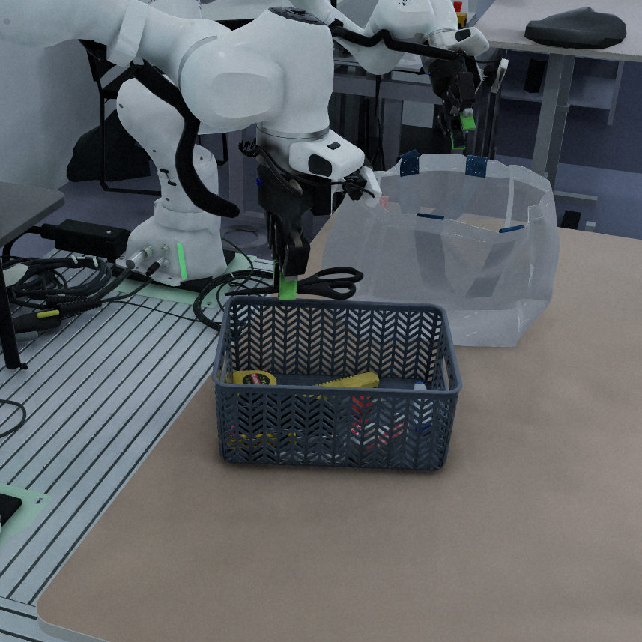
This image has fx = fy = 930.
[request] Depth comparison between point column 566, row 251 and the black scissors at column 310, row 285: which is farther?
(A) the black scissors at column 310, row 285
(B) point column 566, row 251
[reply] (B)
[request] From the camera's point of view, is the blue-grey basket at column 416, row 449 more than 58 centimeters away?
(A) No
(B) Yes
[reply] (B)
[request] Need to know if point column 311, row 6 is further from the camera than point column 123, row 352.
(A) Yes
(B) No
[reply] (A)
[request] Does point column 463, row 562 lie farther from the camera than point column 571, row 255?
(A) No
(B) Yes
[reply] (A)
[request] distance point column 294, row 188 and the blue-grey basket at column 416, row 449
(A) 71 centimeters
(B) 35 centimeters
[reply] (B)
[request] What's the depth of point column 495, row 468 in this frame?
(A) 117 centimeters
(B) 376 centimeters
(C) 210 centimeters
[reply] (A)
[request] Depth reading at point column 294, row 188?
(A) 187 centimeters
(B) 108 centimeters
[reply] (B)
